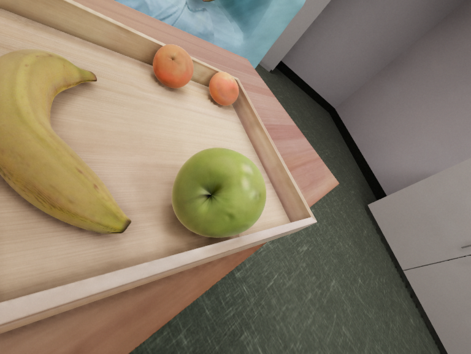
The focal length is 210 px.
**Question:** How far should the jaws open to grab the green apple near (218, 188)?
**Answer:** Approximately 7.5 centimeters.

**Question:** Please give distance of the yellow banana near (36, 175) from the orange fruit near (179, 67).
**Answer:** Approximately 21.4 centimeters.

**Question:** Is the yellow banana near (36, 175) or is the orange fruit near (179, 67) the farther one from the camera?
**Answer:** The orange fruit.

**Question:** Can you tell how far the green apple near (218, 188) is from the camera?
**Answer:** Approximately 15.3 centimeters.

